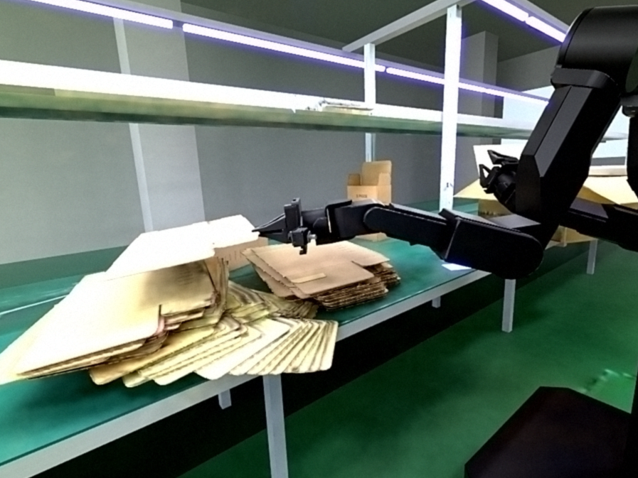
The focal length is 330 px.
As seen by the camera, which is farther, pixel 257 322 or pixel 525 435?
pixel 525 435

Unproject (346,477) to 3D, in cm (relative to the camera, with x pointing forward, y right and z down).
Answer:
(109.9, 8.9, 80.2)

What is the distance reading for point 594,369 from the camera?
63.19 inches

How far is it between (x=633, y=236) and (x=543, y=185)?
17.26 inches

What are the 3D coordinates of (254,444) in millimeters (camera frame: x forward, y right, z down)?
(1247, -251, 786)

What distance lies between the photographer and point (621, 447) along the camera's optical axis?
2.902 feet

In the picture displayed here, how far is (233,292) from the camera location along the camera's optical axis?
0.65 metres

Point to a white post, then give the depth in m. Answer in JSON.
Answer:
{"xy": [447, 187], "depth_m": 1.421}

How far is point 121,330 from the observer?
0.46 metres

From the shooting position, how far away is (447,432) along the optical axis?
4.160 ft

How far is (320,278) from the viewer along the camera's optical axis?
2.159ft

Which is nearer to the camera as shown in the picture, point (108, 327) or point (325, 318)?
point (108, 327)

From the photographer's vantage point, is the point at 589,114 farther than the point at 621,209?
No

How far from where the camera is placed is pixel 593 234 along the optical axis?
825 millimetres

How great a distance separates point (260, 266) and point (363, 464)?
866 mm

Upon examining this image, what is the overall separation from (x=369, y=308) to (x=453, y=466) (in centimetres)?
84.1

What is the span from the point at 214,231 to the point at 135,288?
0.595 feet

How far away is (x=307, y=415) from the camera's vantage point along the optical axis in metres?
1.38

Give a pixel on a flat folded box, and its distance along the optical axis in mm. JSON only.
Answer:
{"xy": [109, 370], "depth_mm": 422}
